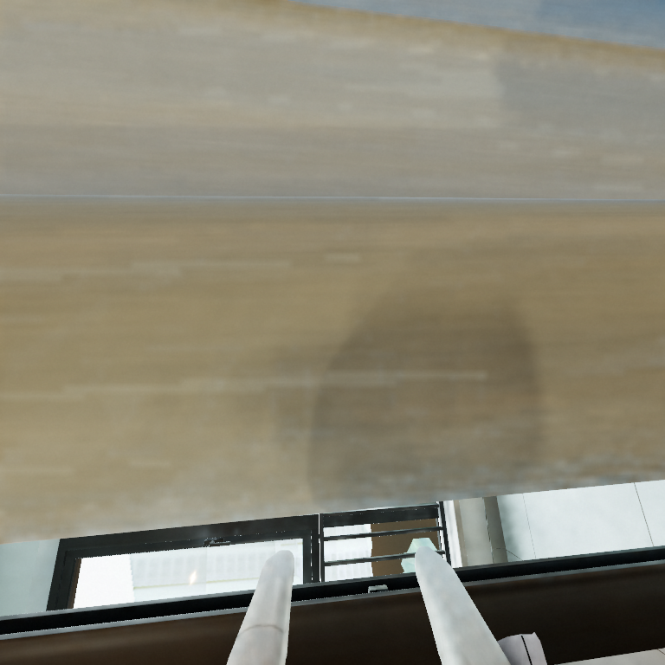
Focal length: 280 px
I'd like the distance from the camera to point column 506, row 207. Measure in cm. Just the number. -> 9.3
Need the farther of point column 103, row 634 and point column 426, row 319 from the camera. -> point column 103, row 634
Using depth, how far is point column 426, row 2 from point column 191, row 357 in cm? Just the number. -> 34.7
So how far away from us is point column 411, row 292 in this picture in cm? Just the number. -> 6.9
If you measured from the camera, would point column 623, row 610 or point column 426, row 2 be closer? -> point column 426, row 2
